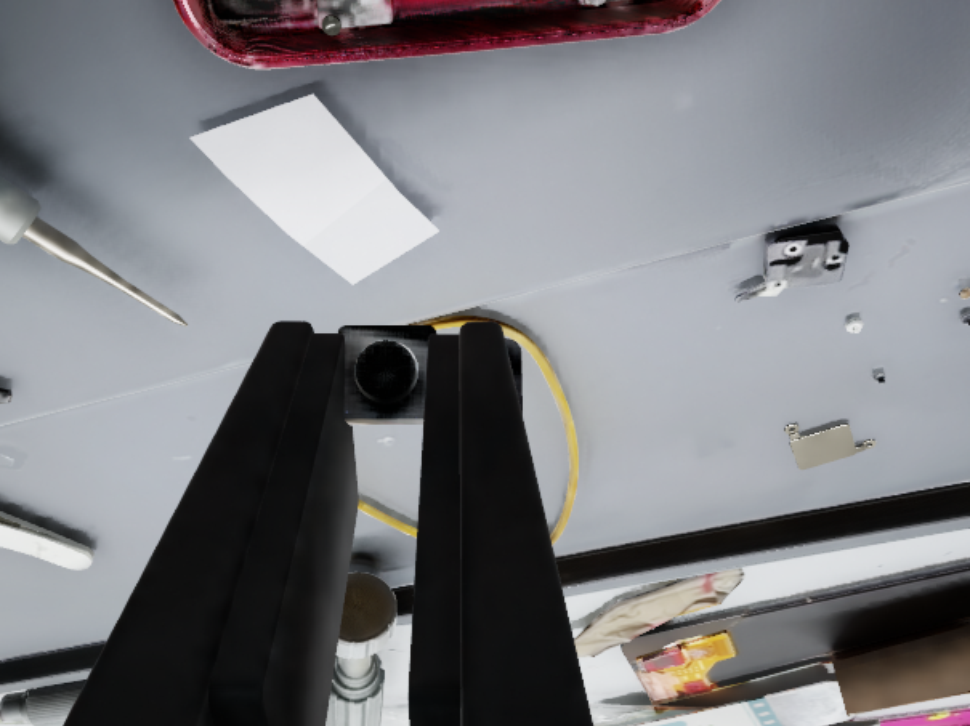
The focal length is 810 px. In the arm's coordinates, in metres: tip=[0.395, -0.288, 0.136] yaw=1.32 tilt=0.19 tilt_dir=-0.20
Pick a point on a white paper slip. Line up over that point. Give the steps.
White paper slip: at (308, 151)
Where the gripper would land: (407, 187)
Error right in the image ≈ -0.013 m
Error up in the image ≈ 0.007 m
Image right, in the arm's axes = (cos(yaw), sin(yaw)) = (cos(1.32), sin(1.32)) = (0.248, 0.969)
Image up, in the arm's axes = (-sin(yaw), cos(yaw)) = (-0.969, 0.248)
Move = error right × image right + error up × image up = -0.013 × (0.248, 0.969) + 0.007 × (-0.969, 0.248) = (-0.010, -0.011) m
Goal = tip + move = (0.395, -0.288) + (-0.010, -0.011) = (0.385, -0.299) m
Distance to move = √((-0.010)² + (-0.011)²) = 0.015 m
Lined up before the move (within 0.02 m)? 0.015 < 0.02, so yes
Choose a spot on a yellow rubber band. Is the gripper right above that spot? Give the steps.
Yellow rubber band: at (566, 417)
Where the gripper would land: (407, 187)
Error right in the image ≈ 0.028 m
Error up in the image ≈ -0.049 m
Image right, in the arm's axes = (cos(yaw), sin(yaw)) = (cos(1.32), sin(1.32)) = (0.248, 0.969)
Image up, in the arm's axes = (-sin(yaw), cos(yaw)) = (-0.969, 0.248)
Move = error right × image right + error up × image up = 0.028 × (0.248, 0.969) + (-0.049) × (-0.969, 0.248) = (0.054, 0.015) m
Goal = tip + move = (0.395, -0.288) + (0.054, 0.015) = (0.449, -0.273) m
Distance to move = √(0.054² + 0.015²) = 0.056 m
Lined up (within 0.02 m)? 0.056 ≥ 0.02, so no
